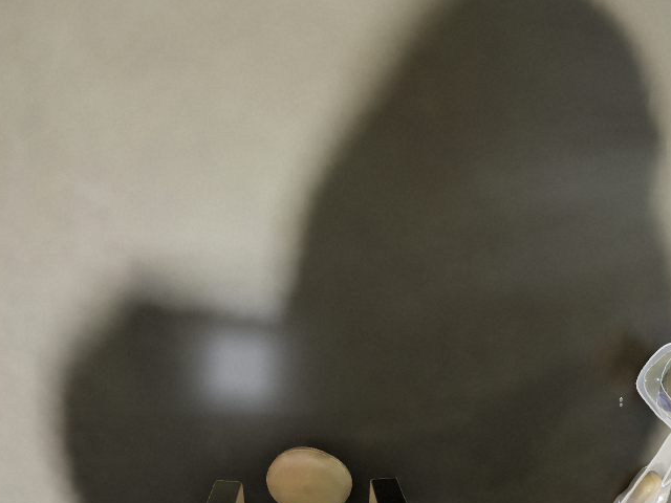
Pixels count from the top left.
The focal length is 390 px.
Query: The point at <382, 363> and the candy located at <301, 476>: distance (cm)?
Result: 3.9
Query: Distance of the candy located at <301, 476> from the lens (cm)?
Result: 9.4
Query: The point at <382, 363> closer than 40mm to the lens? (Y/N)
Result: N
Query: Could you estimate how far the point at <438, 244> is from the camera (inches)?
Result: 4.1
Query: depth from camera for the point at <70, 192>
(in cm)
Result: 9.6
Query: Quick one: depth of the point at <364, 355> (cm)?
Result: 10.1
